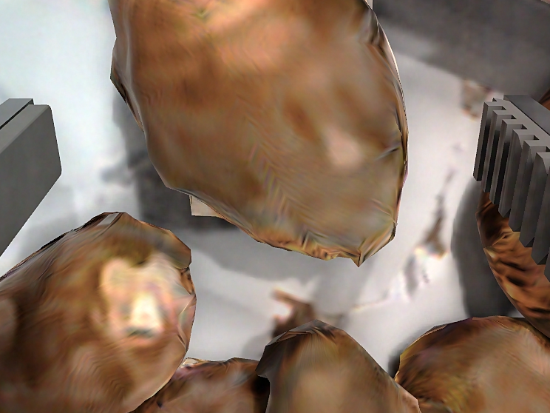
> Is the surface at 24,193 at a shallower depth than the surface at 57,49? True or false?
true
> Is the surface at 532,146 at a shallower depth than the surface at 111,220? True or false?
true
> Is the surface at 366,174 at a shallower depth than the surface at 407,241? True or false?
true
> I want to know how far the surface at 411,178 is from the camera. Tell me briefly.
That's 142 millimetres.
